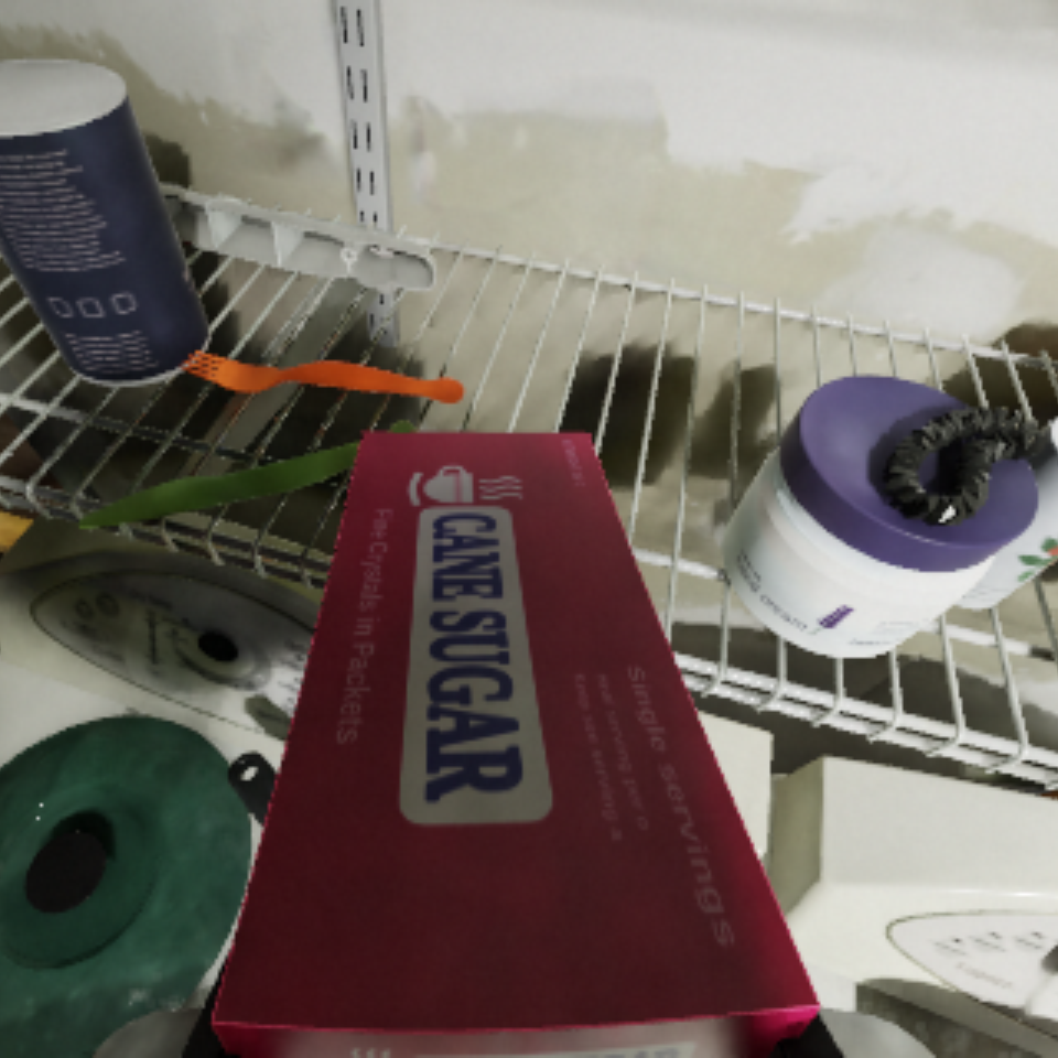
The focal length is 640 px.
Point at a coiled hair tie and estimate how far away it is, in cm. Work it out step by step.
Pixel: (963, 497)
Opposite edges: (926, 423), (988, 488)
Apparent span = √((988 - 926)² + (488 - 423)²) = 90 px
Actual span ≈ 3.2 cm
Depth = focal length × actual span / apparent span = 640 × 3.2 / 90 = 22.8 cm
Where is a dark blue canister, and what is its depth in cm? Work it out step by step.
Pixel: (104, 315)
Opposite edges: (3, 258), (153, 168)
Apparent span = √((153 - 3)² + (258 - 168)²) = 175 px
Actual span ≈ 8.3 cm
Depth = focal length × actual span / apparent span = 640 × 8.3 / 175 = 30.4 cm
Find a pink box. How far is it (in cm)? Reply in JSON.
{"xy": [560, 775], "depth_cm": 9.4}
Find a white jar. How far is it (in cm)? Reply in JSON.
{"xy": [765, 540], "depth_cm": 27.3}
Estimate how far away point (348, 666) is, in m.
0.113
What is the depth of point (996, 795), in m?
0.441
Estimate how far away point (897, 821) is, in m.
0.449
